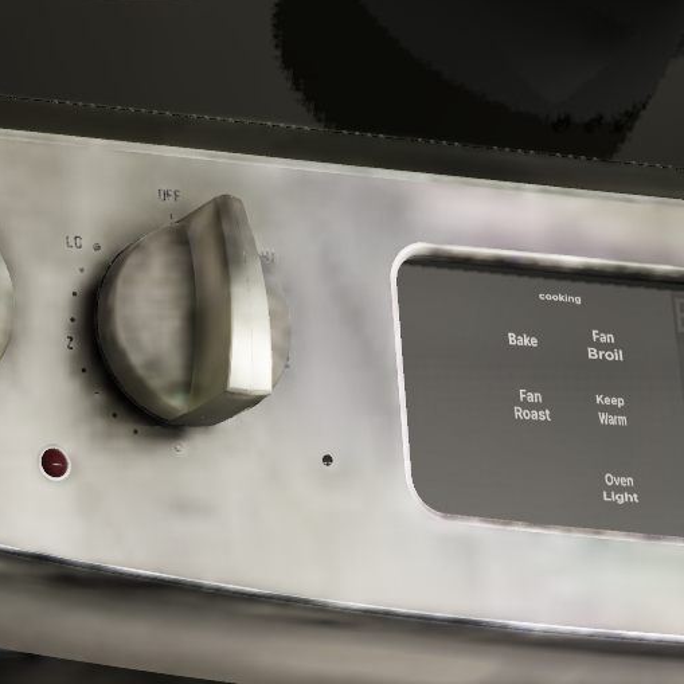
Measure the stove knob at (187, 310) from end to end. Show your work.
Actual size ≈ 5.1 cm
Edge pixels: (152, 232), (235, 415)
Size in the image = sqrt((235 - 152)^2 + (415 - 232)^2) = 201 px
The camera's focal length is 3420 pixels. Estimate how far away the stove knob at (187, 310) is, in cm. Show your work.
Depth = focal length * actual size / size in the image = 3420 * 5.1 / 201 = 86.8 cm
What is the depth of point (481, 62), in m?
0.984
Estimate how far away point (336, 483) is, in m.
0.890
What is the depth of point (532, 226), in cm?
94.1
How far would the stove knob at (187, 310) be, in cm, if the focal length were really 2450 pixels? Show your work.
Depth = focal length * actual size / size in the image = 2450 * 5.1 / 201 = 62.2 cm
